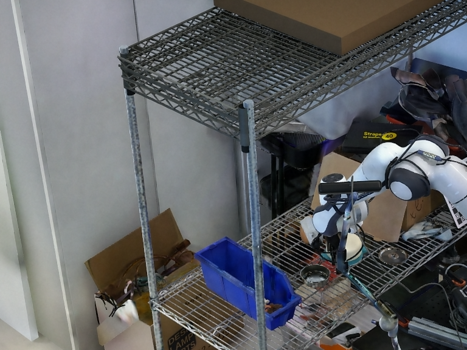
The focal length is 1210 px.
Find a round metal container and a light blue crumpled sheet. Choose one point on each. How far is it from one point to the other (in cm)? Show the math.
Round metal container: at (321, 273), depth ≈ 398.6 cm
Light blue crumpled sheet: at (428, 226), depth ≈ 416.8 cm
Gap across the image ≈ 40.8 cm
Depth gap = 416.8 - 398.6 = 18.2 cm
Distance = √(gap across the image² + depth gap²) = √(40.8² + 18.2²) = 44.7 cm
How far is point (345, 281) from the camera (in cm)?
435.7
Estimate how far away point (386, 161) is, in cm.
340.8
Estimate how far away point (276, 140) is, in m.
4.68
